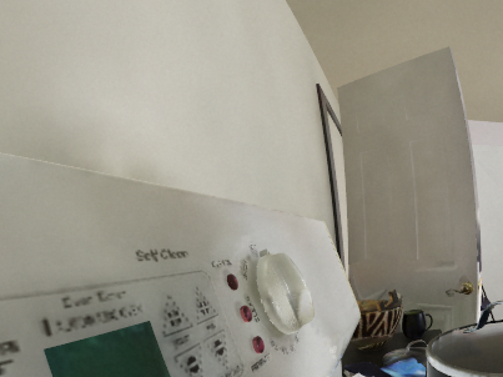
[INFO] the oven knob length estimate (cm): 5.4
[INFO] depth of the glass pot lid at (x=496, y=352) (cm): 21.0
